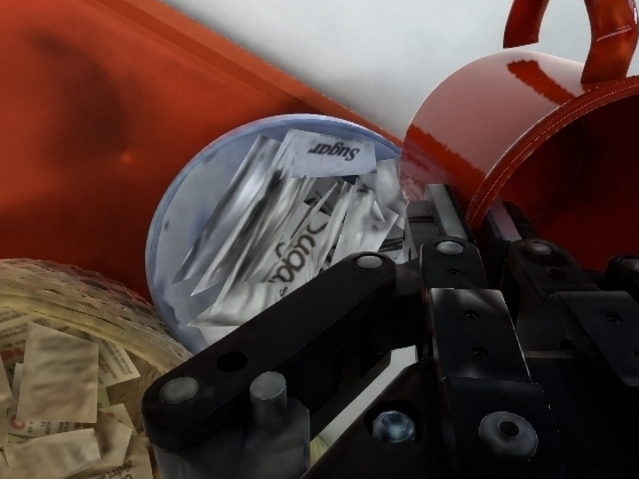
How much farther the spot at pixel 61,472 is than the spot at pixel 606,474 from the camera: 25cm.
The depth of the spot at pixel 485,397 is 7cm.
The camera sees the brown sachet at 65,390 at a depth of 29cm.
